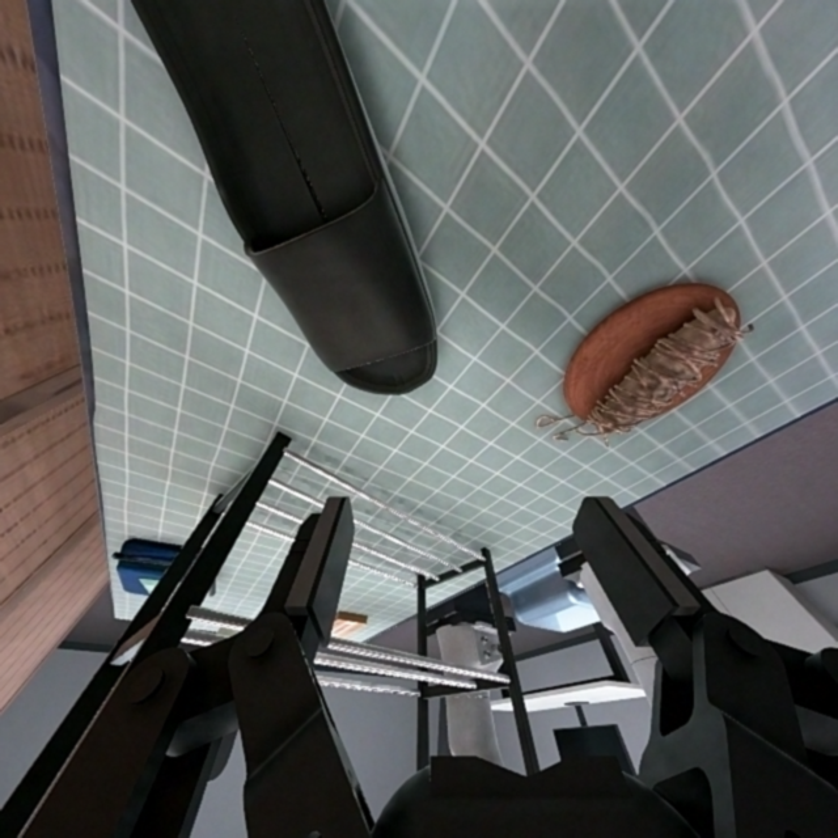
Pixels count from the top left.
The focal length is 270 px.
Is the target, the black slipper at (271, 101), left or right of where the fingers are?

Left

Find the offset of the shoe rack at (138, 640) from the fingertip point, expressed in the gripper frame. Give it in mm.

Left 235 millimetres, then down 171 millimetres, then forward 18 millimetres

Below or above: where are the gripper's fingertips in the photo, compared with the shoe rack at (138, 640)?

Above

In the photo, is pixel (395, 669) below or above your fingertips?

Below

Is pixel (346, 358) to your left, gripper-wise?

Yes

